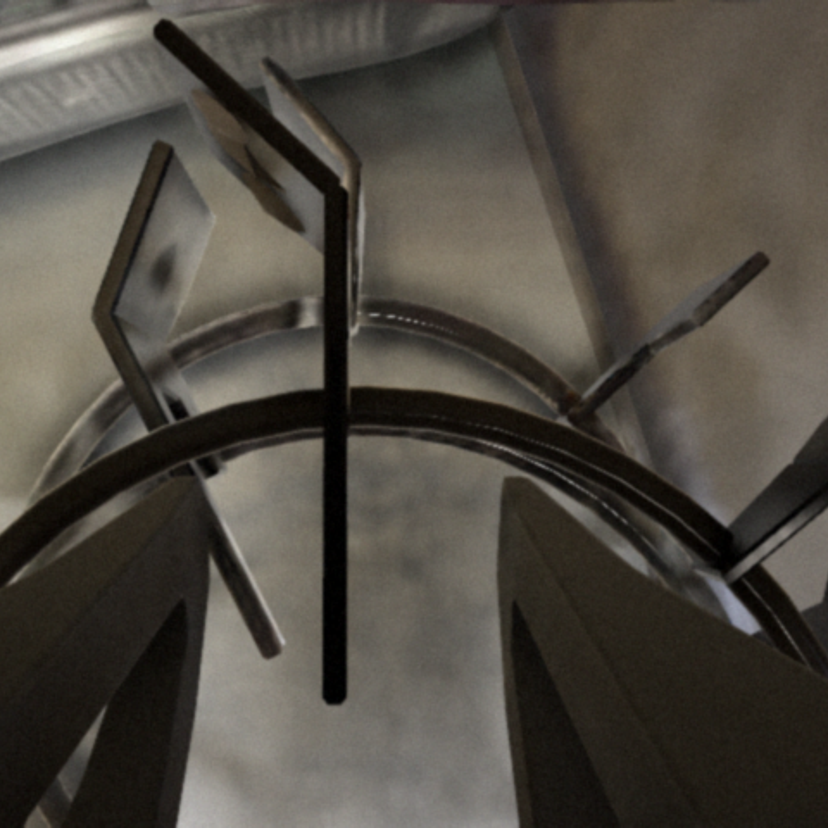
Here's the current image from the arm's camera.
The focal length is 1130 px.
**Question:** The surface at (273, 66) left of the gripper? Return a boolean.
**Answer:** True

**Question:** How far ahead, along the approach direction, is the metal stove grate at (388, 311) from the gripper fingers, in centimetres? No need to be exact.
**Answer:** About 12 centimeters along the axis.

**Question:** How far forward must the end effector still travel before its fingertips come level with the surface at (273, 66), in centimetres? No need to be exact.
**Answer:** Approximately 11 centimeters.

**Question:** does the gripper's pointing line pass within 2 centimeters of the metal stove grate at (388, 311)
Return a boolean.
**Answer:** False

